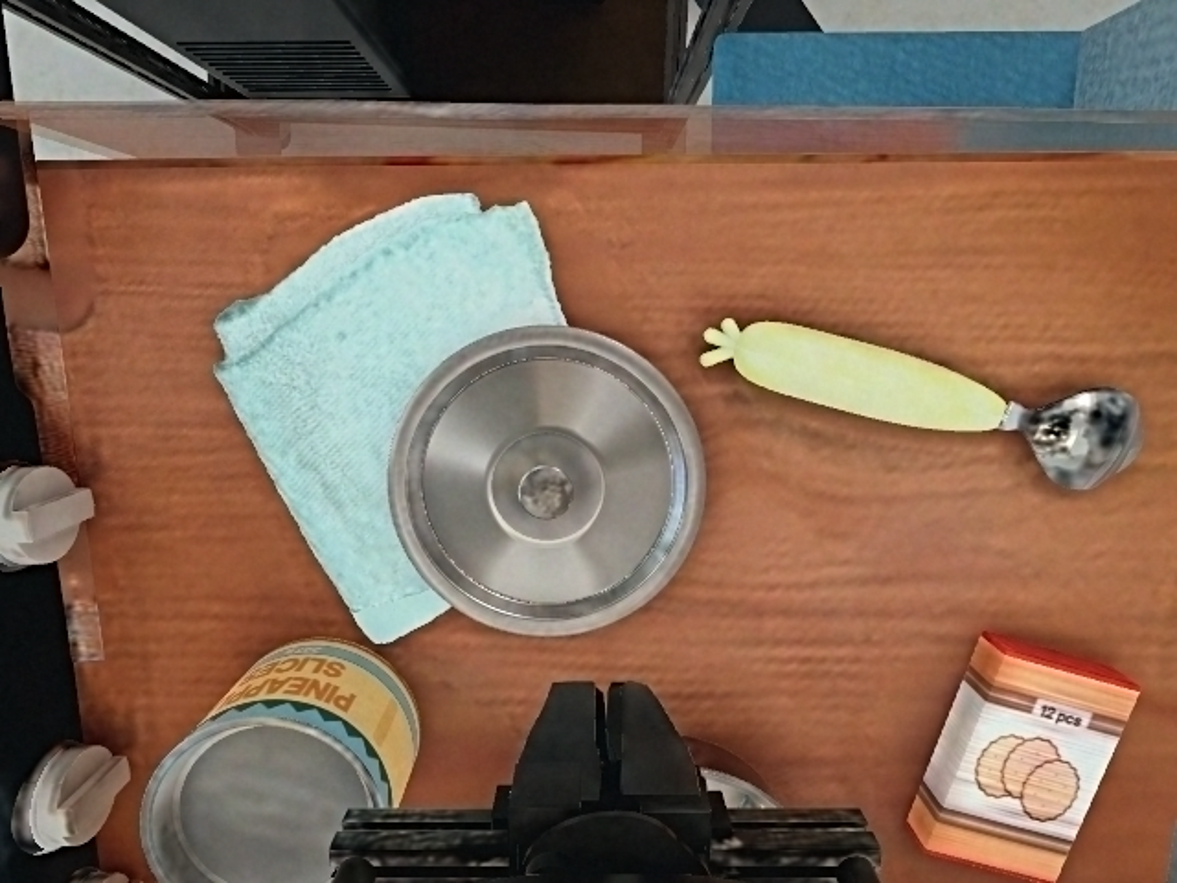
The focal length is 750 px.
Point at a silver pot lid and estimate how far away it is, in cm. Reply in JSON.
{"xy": [536, 447], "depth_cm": 23.2}
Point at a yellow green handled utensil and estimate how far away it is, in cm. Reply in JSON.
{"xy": [797, 363], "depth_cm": 21.8}
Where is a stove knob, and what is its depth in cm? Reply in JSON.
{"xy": [67, 804], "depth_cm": 23.2}
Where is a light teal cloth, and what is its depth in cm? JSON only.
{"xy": [407, 284], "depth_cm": 22.8}
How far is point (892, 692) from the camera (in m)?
0.258
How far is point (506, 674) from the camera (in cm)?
25.6
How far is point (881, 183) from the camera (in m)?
0.229
